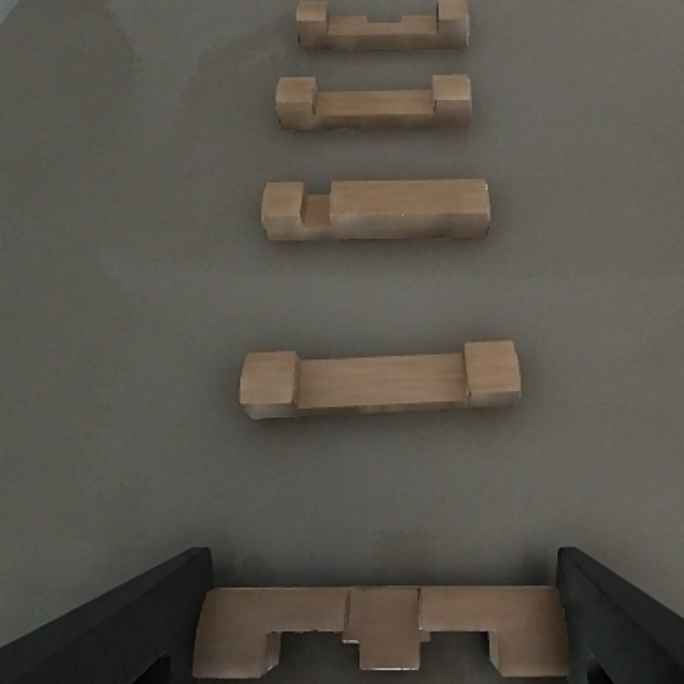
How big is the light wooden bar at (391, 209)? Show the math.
True size ~ 5.6 cm
Endpoints: (261, 211), (489, 208)
Apparent size = sqrt((489 - 261)**2 + (211 - 208)**2) = 228 px
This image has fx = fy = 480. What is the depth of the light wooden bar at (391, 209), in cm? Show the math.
Distance from the camera = focal length * true size / apparent size = 480 * 5.6 / 228 = 11.8 cm
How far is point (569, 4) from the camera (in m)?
0.18
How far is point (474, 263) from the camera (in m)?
0.12
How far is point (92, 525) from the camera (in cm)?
9.3
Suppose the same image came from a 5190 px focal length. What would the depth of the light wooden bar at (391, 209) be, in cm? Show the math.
Distance from the camera = focal length * true size / apparent size = 5190 * 5.6 / 228 = 127.5 cm
